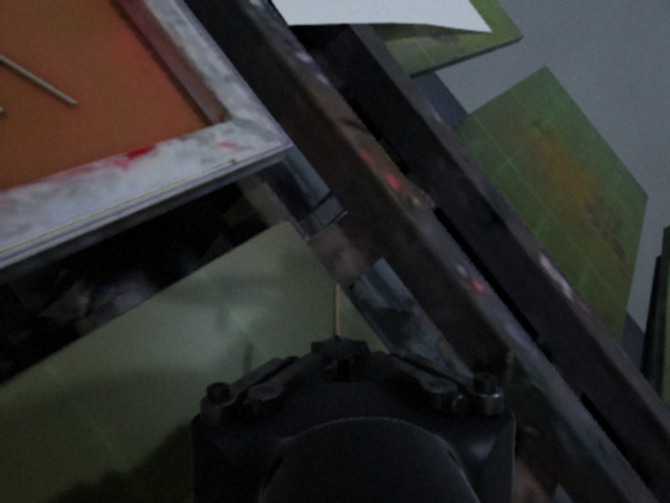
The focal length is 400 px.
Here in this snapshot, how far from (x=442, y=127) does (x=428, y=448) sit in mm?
448

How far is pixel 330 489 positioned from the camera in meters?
0.067

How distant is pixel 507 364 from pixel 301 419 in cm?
31.7

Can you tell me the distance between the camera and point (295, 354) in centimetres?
29.6

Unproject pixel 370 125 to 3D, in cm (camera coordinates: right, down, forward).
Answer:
(5.2, -18.1, 57.2)

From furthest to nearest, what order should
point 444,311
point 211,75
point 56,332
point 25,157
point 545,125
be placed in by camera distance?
point 545,125 → point 56,332 → point 444,311 → point 211,75 → point 25,157

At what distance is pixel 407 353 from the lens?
158.2 cm

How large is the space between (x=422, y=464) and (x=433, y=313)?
336 mm

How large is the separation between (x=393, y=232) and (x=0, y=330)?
3.376 ft

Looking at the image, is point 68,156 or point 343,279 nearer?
point 68,156

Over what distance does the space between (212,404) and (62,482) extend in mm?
153

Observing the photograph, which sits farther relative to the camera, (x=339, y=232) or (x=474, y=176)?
(x=474, y=176)

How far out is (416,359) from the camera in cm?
14.2

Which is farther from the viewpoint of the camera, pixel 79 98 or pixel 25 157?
pixel 79 98

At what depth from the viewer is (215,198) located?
0.426m

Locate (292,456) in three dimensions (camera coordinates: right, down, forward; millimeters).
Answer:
(-9, 43, 84)

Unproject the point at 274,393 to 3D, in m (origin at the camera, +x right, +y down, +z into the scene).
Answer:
(-0.018, 0.041, 0.116)

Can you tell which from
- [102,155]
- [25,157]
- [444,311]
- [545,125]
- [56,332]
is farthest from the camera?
[545,125]

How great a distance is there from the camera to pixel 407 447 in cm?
7.8

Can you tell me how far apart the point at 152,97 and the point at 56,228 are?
5.82 inches

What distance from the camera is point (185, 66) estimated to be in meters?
0.330

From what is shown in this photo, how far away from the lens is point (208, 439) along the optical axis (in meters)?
0.104

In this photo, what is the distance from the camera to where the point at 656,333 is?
0.678 metres
